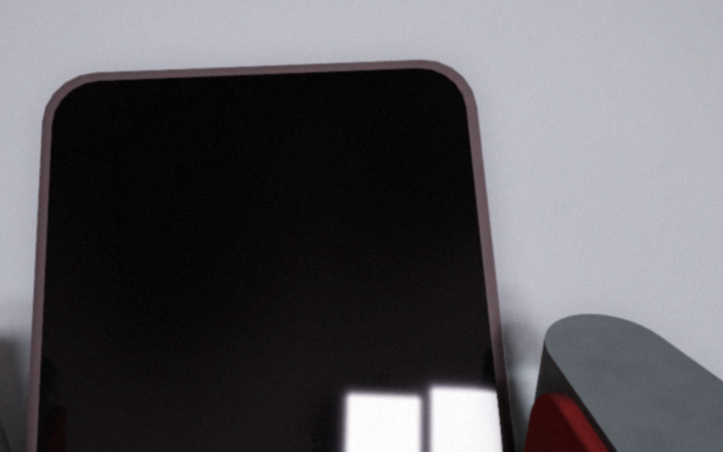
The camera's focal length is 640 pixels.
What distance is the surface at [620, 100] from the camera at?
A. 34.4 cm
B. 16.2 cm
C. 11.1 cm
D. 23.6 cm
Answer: B
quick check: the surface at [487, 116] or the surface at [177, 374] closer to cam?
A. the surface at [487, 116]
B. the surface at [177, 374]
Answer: B
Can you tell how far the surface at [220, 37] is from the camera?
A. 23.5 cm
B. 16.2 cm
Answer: B
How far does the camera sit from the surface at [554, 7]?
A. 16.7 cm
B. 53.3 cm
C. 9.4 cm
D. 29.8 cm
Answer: A
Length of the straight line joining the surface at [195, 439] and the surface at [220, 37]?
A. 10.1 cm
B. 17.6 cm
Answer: A
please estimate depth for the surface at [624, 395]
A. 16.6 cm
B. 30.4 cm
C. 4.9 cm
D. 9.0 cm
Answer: D
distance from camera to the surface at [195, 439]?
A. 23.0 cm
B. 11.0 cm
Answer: B
